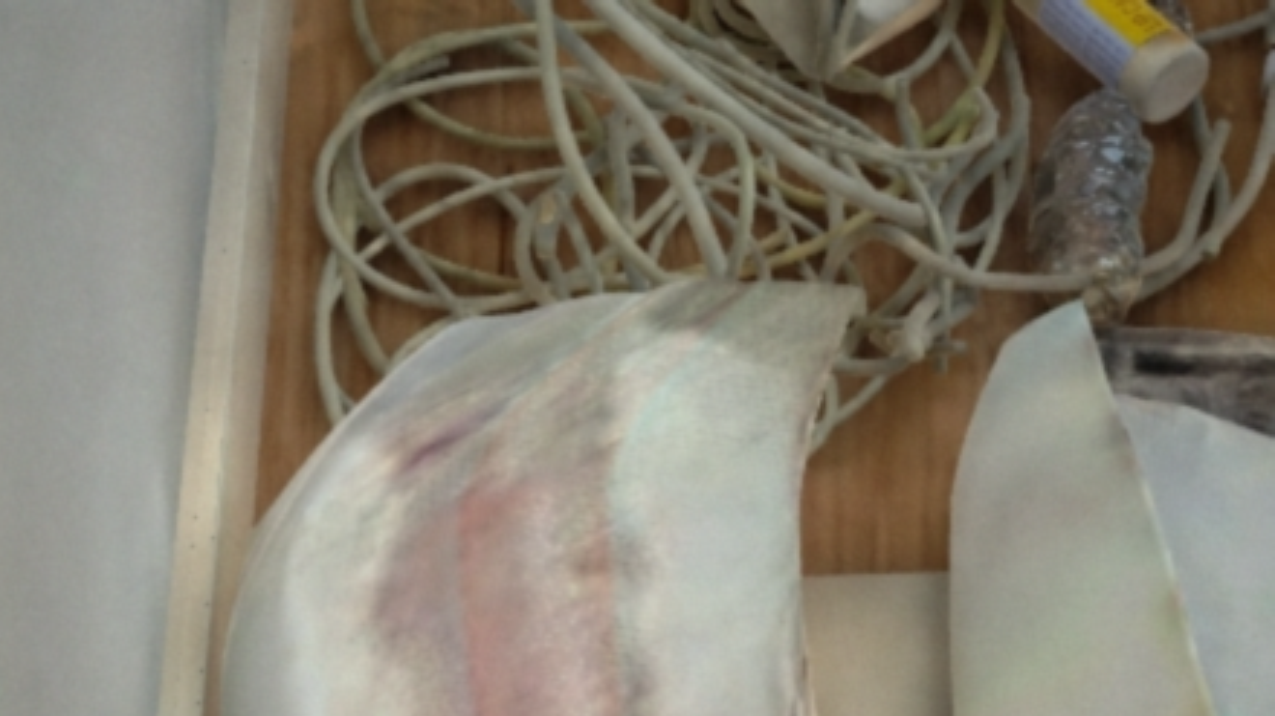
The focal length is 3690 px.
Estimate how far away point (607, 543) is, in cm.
76.1
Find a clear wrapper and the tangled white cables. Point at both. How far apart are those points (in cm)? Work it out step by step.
Clear wrapper: at (1102, 207), depth ~ 90.7 cm
Tangled white cables: at (940, 308), depth ~ 87.3 cm
Gap in the image plane ~ 5.2 cm
Depth gap = 90.7 - 87.3 = 3.4 cm
Distance = sqrt(gap in the image plane**2 + depth gap**2) = sqrt(5.2**2 + 3.4**2) = 6.2 cm
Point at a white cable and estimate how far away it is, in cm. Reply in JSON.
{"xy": [1169, 276], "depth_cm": 91.6}
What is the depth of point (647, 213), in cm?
92.8
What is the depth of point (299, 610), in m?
0.76
